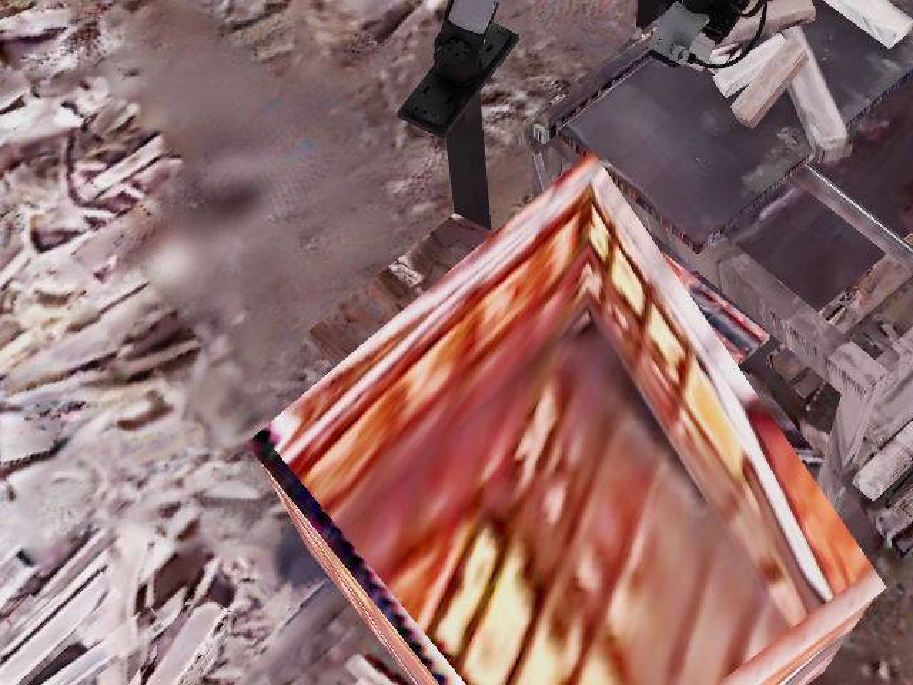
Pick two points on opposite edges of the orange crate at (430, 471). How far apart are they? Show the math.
Actual size ≈ 55.4 cm
Edge pixels: (376, 635), (749, 384)
Size in pixels = √((749 - 376)² + (635 - 384)²) = 450 px
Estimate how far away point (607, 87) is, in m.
2.534
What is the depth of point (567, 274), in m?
2.453
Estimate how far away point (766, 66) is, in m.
2.454
